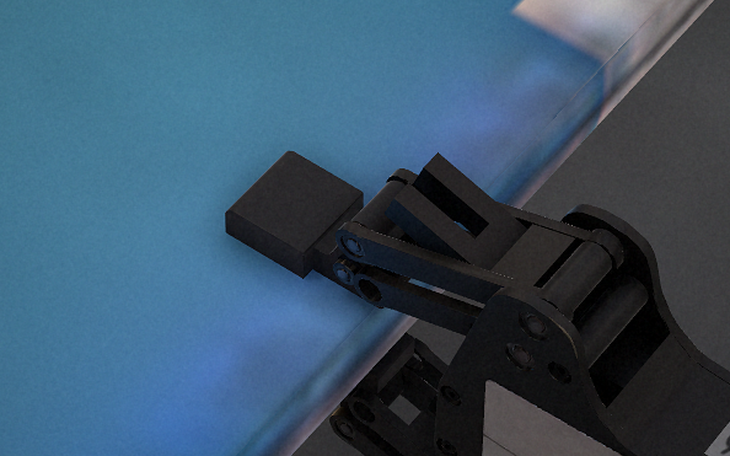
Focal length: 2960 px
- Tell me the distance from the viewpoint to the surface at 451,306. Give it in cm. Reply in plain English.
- Roughly 51.4 centimetres.
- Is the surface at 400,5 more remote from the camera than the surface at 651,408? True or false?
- True.
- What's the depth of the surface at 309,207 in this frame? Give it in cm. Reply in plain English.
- It's roughly 53.9 centimetres from the lens.
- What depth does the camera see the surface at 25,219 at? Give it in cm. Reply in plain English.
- It's roughly 54.5 centimetres from the lens.
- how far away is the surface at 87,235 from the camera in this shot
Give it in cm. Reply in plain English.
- Estimated at 54.3 centimetres.
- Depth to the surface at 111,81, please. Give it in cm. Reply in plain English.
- The depth is 56.7 centimetres.
